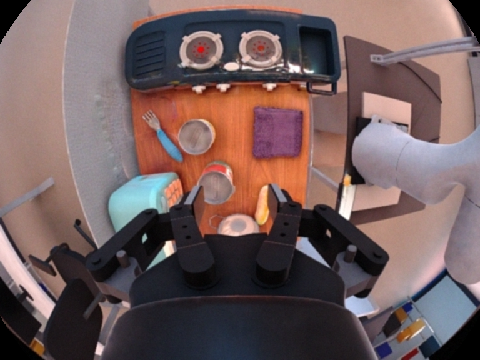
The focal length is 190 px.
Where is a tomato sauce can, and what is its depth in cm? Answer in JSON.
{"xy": [210, 179], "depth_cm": 34.4}
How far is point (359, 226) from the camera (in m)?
1.36
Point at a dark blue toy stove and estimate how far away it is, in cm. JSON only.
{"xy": [253, 32], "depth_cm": 28.1}
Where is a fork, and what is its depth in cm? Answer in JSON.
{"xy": [155, 127], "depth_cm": 37.3}
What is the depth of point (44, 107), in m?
0.90
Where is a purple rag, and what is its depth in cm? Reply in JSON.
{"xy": [270, 139], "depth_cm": 38.4}
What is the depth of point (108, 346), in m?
0.02
